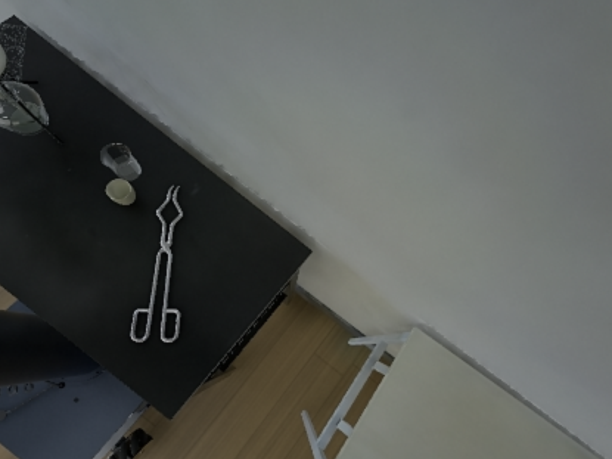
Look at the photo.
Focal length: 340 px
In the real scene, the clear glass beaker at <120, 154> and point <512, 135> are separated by 0.704 meters, point to point.
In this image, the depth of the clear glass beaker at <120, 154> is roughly 0.729 meters.
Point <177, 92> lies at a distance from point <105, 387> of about 0.882 meters.
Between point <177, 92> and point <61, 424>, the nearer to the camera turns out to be point <177, 92>.
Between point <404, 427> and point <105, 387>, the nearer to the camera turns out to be point <404, 427>.
